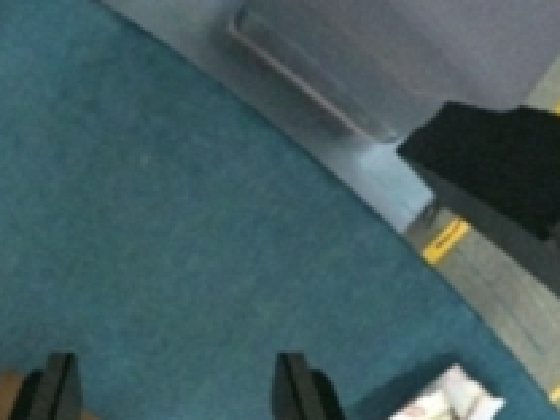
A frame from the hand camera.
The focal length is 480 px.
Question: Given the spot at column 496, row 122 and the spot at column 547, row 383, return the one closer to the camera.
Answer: spot at column 496, row 122

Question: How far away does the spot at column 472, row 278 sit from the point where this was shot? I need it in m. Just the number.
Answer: 1.25

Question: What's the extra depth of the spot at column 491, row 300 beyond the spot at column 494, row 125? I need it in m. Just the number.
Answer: 0.70

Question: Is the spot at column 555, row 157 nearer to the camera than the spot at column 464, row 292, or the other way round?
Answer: spot at column 555, row 157

